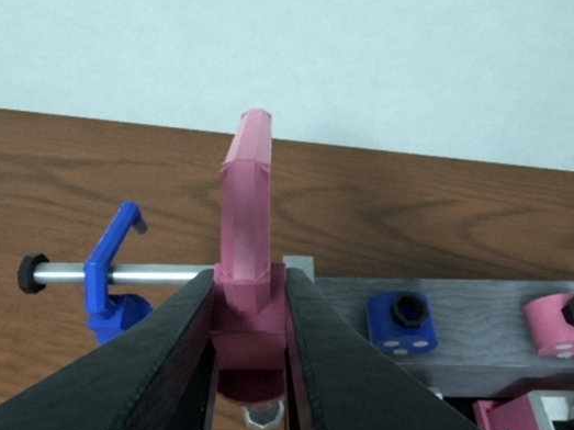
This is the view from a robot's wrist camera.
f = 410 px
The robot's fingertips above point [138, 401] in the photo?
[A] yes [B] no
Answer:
A
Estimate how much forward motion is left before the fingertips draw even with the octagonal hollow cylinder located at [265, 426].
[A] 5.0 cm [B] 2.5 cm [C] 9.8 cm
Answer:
B
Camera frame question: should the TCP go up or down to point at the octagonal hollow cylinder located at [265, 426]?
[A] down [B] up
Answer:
A
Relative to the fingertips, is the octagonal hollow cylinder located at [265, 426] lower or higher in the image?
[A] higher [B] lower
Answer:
B
